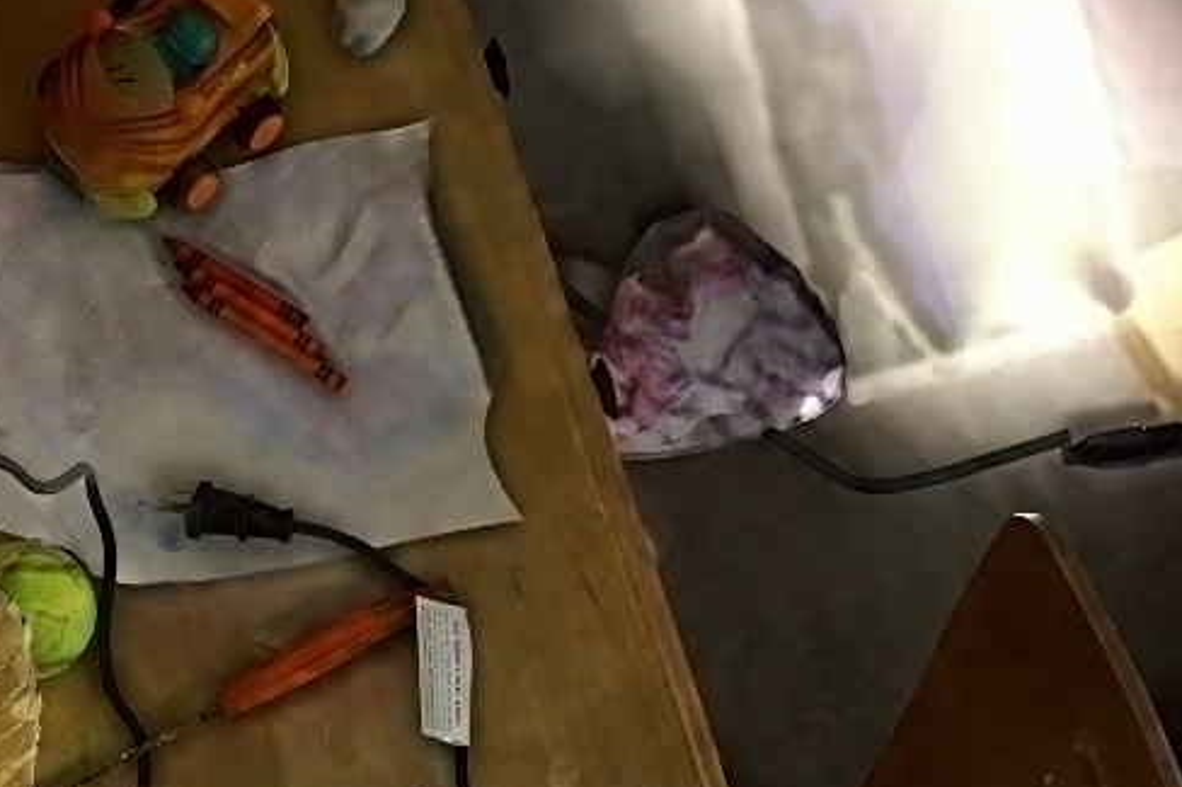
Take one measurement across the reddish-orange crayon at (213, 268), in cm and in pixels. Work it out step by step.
Actual size ≈ 8.1 cm
Edge pixels: (162, 238), (308, 324)
Size in pixels = √((308 - 162)² + (324 - 238)²) = 169 px
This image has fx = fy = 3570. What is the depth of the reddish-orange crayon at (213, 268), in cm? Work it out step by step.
Distance = focal length · actual size / size in pixels = 3570 · 8.1 / 169 = 171.1 cm
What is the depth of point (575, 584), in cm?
163.3
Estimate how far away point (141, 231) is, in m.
1.682
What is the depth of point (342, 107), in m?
1.708
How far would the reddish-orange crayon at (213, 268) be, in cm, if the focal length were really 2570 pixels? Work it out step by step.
Distance = focal length · actual size / size in pixels = 2570 · 8.1 / 169 = 123.2 cm
